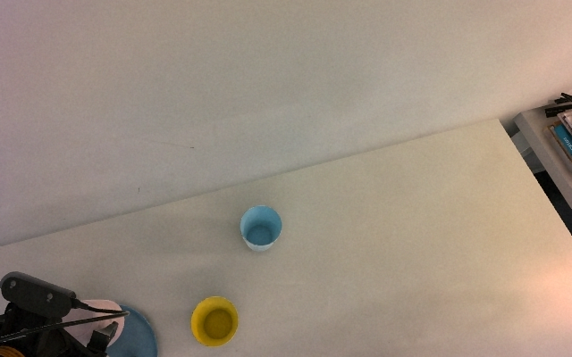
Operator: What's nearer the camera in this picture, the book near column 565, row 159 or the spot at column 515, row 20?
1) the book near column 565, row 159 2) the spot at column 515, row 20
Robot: 2) the spot at column 515, row 20
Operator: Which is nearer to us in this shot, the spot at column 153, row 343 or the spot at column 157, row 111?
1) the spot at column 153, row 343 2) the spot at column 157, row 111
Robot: 2) the spot at column 157, row 111
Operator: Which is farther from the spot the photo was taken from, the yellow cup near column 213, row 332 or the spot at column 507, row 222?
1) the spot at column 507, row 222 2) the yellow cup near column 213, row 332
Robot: 1) the spot at column 507, row 222
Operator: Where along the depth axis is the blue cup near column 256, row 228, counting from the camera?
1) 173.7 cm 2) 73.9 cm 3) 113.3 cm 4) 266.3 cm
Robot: 2) 73.9 cm
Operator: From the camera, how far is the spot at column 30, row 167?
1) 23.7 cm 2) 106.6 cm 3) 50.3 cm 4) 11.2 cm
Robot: 3) 50.3 cm
